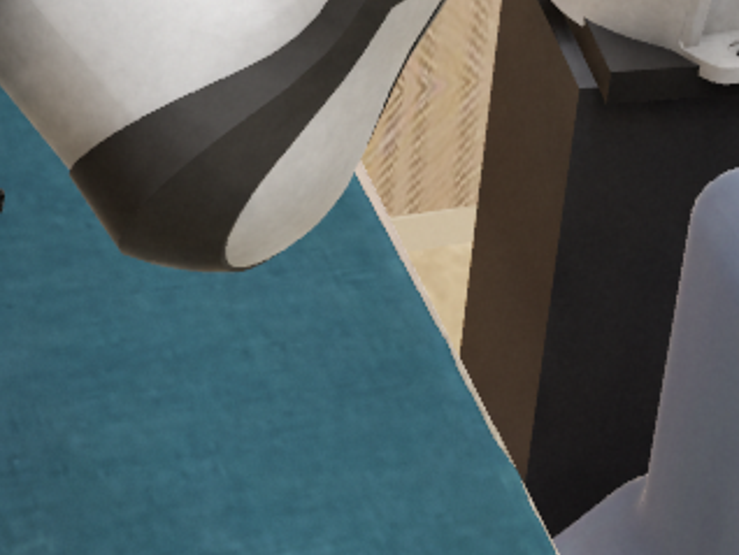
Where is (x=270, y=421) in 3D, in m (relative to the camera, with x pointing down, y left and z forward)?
(0.064, 0.044, 1.575)

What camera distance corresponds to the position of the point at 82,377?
1590 millimetres

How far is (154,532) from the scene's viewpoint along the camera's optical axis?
1512 mm

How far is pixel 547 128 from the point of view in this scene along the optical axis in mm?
1865

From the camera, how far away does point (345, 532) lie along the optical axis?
4.990 feet

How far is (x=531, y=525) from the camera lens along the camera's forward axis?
5.031 ft

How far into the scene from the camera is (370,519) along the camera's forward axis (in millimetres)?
1529

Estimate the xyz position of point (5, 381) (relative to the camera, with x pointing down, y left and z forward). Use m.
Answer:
(0.047, 0.162, 1.583)

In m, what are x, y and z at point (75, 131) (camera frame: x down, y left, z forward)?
(-0.047, 0.093, 1.130)

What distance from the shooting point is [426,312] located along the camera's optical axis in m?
1.645

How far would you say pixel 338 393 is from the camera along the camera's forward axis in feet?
5.230

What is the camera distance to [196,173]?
1106 millimetres
